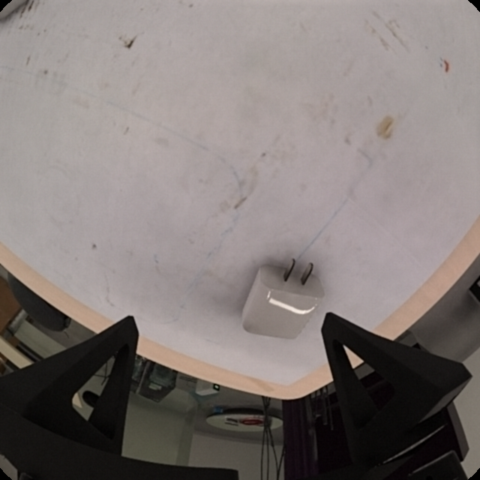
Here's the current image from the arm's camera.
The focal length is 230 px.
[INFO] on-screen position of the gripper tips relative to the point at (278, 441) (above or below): above
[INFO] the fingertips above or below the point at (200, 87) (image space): below
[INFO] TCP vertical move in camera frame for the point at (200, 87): up
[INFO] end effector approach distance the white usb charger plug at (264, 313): 32 mm
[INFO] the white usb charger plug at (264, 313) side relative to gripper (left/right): right
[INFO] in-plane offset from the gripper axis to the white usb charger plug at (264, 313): right: 23 mm and down: 20 mm
